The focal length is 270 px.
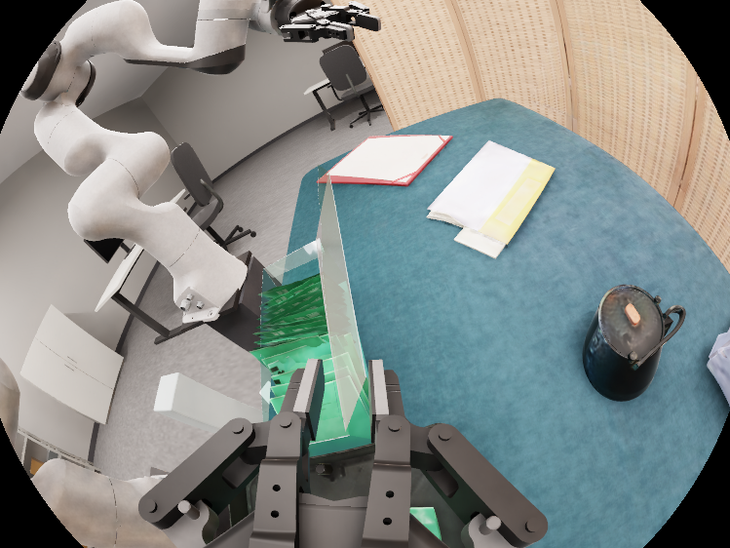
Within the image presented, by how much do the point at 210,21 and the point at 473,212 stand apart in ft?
1.74

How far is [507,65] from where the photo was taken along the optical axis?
0.79 metres

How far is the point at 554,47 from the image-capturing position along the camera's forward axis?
21.45 inches

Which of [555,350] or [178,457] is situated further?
[178,457]

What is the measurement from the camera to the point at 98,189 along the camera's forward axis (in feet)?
0.87

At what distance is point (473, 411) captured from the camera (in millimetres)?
222

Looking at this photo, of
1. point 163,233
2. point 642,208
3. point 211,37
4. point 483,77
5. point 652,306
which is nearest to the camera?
point 652,306

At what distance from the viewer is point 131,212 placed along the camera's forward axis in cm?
32.5

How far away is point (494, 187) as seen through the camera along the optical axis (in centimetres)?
38.8

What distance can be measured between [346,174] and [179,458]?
185.7 centimetres

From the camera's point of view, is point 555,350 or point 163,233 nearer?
point 555,350

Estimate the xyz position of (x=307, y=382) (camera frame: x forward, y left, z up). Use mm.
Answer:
(111, 26, -48)

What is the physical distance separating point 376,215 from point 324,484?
0.42 meters

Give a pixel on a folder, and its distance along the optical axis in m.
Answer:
[366, 166], 0.621 m

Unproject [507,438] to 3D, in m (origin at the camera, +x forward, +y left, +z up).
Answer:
(0.191, -0.131, -0.150)

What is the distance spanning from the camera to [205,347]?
1.67 m

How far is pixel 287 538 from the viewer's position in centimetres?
4.3

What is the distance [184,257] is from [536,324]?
0.57 m
